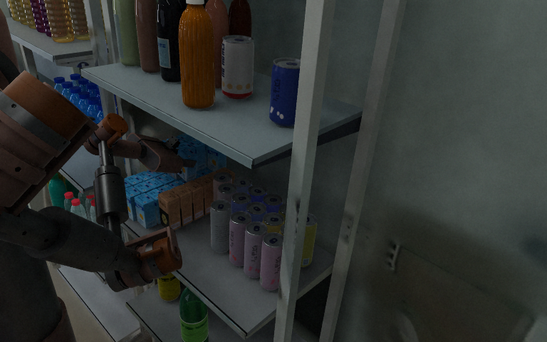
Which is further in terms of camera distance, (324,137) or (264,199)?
(264,199)

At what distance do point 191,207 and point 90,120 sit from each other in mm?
715

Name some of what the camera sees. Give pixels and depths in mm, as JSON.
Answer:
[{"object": "tan drink carton", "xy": [186, 216], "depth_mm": 1126}, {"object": "orange bottle", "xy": [202, 55], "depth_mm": 725}]

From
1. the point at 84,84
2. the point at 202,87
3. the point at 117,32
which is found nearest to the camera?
the point at 202,87

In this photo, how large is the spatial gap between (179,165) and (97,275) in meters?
0.765

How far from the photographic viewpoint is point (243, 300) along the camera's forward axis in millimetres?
913

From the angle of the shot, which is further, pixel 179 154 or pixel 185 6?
pixel 179 154

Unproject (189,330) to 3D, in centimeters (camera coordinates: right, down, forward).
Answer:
(-24.7, 47.0, 114.4)

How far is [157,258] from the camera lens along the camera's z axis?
0.673 meters

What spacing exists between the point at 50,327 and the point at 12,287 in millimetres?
170

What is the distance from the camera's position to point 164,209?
1.077m

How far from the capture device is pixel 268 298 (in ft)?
3.022

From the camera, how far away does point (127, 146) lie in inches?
36.58

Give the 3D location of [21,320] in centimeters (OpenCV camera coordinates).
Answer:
(-52.9, 31.3, 81.4)

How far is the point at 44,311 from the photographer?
855 mm

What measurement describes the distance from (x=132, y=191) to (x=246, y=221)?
1.267 ft

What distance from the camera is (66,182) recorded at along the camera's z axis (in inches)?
67.21

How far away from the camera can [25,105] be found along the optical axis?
36.0 cm
